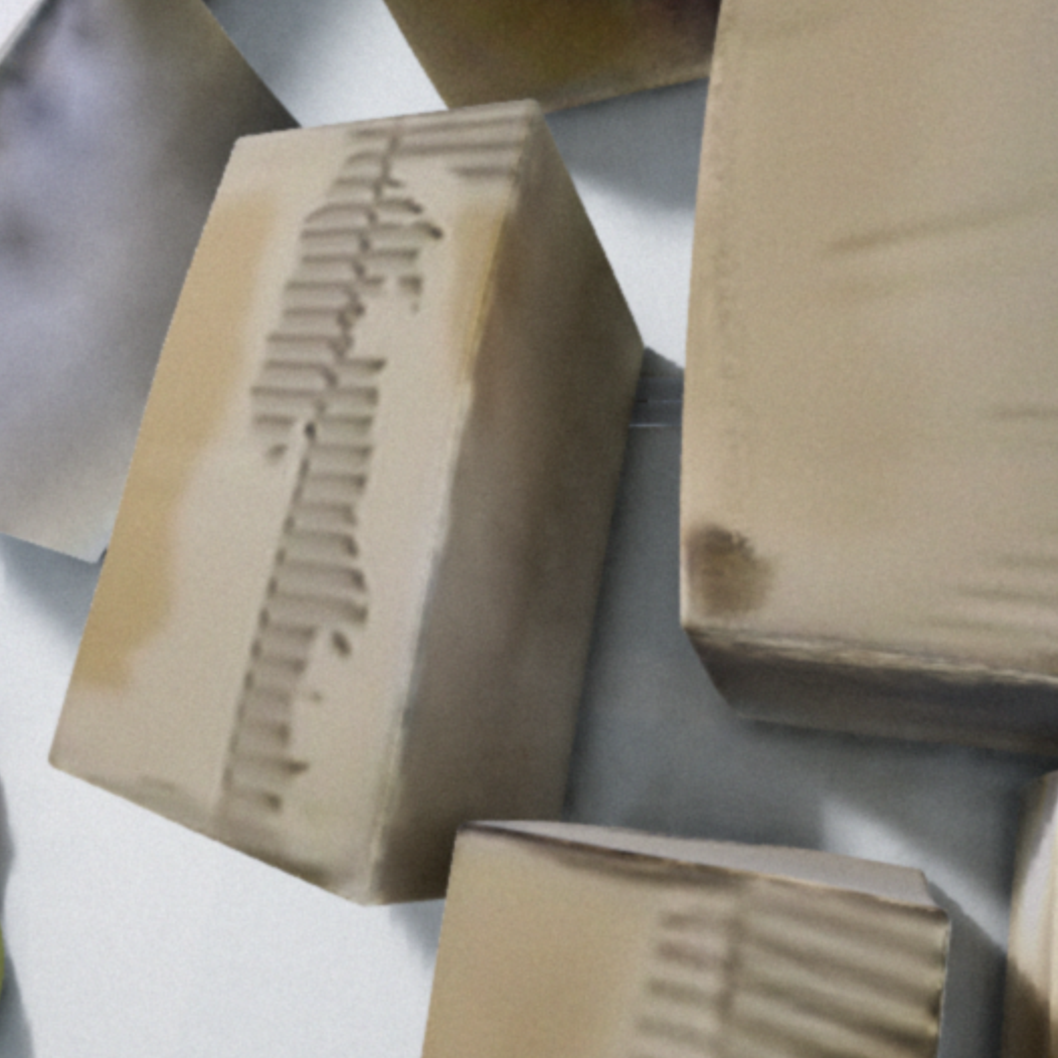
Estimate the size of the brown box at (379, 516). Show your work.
Real span: about 19.3 cm
Edges: (280, 870), (496, 102)
Span in pixels = sqrt((496 - 280)^2 + (870 - 102)^2) = 798 px
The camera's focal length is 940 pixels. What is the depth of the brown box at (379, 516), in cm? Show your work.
Distance = focal length * real span / span in pixels = 940 * 19.3 / 798 = 22.7 cm
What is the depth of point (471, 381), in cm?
22.4
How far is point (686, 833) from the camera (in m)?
0.299
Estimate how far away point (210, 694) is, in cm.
22.4
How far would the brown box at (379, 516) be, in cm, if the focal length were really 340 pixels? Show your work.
Distance = focal length * real span / span in pixels = 340 * 19.3 / 798 = 8.2 cm
